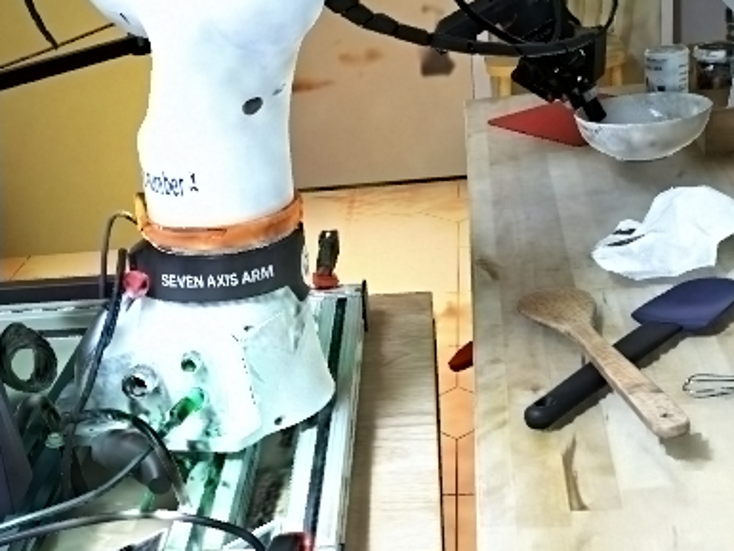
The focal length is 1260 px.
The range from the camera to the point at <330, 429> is 95.6 cm.
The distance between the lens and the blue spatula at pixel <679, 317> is 102.7 cm.
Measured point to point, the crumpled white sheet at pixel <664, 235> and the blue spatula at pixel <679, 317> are 15.6 cm apart.
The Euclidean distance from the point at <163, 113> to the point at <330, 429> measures 27.1 cm.
